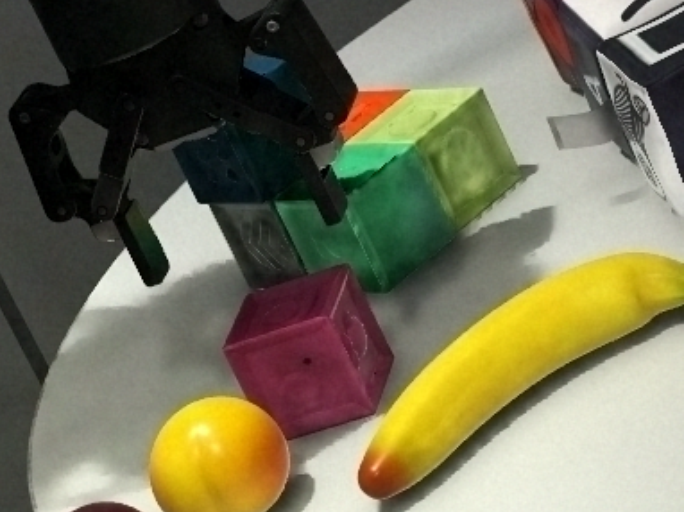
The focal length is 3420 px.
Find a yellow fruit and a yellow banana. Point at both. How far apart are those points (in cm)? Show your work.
Yellow fruit: pixel (221, 457), depth ≈ 146.9 cm
Yellow banana: pixel (491, 366), depth ≈ 146.4 cm
Difference across the image ≈ 12.2 cm
Depth difference = 146.9 - 146.4 = 0.5 cm
Distance = √(difference across the image² + depth difference²) = √(12.2² + 0.5²) = 12.2 cm
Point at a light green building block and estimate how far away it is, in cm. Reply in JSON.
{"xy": [459, 140], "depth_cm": 168.6}
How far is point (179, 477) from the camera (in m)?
1.475
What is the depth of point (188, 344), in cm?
171.6
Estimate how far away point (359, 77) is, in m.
1.964
